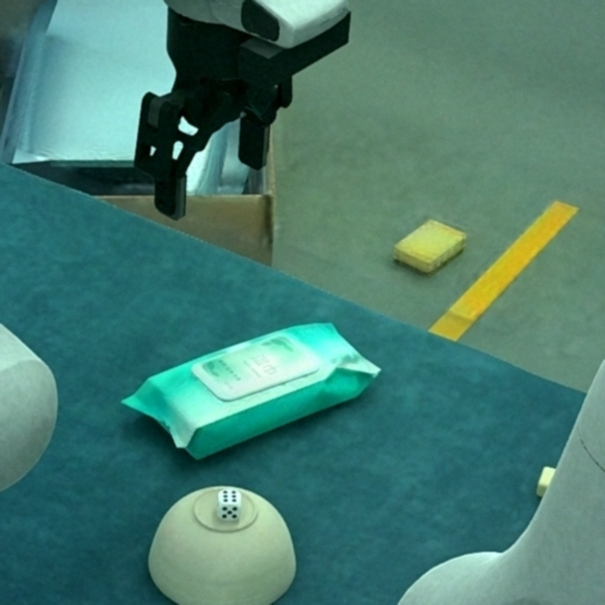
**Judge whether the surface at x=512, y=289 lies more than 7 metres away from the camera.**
no

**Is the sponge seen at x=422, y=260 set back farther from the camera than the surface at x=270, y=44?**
yes

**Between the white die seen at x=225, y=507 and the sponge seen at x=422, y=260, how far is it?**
1.65 metres

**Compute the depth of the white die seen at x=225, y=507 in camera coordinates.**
1.73 metres

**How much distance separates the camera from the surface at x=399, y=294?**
3.32 metres

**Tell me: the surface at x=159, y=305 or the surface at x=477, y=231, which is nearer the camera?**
the surface at x=159, y=305

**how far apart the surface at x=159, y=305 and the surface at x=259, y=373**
0.18 metres

